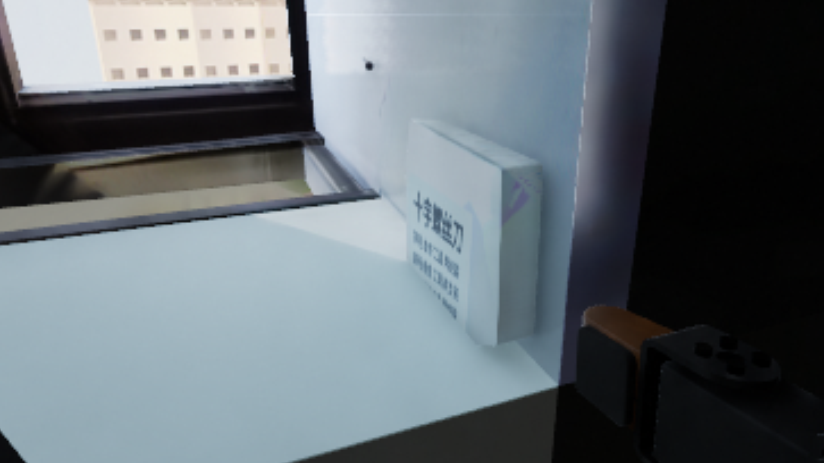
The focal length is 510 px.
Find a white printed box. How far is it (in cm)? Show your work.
Location: (473, 187)
Edges: (474, 134), (474, 339)
Size in pixels = 339 - 134 = 205 px
Real size ~ 11.4 cm
Distance from the camera = focal length * real size / size in pixels = 510 * 11.4 / 205 = 28.4 cm
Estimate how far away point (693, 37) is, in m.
0.413
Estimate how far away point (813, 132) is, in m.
0.499
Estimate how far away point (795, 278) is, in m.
0.352
